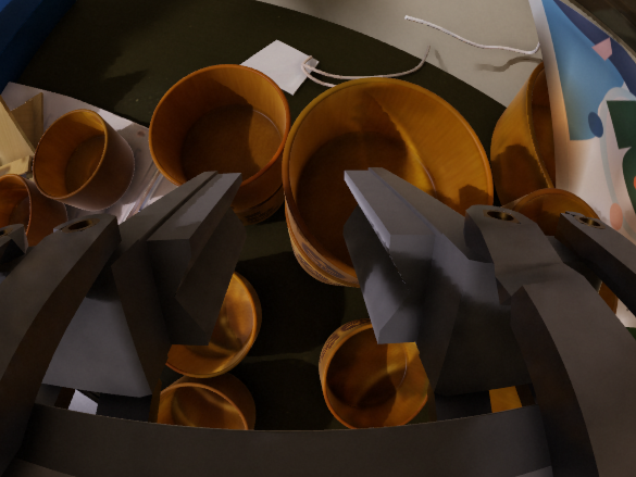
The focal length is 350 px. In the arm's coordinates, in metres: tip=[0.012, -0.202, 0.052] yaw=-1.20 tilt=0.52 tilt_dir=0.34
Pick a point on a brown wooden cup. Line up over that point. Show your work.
Brown wooden cup: at (85, 159)
Going straight down, the gripper lands at: (293, 216)
Gap right in the image ≈ -0.199 m
Gap up in the image ≈ 0.100 m
Image right, in the arm's axes = (cos(yaw), sin(yaw)) = (cos(-1.20), sin(-1.20)) = (0.362, -0.932)
Image up, in the arm's axes = (-sin(yaw), cos(yaw)) = (0.932, 0.362)
Move = gap right × image right + gap up × image up = -0.199 × (0.362, -0.932) + 0.100 × (0.932, 0.362) = (0.021, 0.222) m
New position = tip + move = (0.012, -0.202) + (0.021, 0.222) = (0.033, 0.020) m
Length of the move = √(0.021² + 0.222²) = 0.223 m
Lined up before the move (within 0.02 m)? 0.223 ≥ 0.02, so no
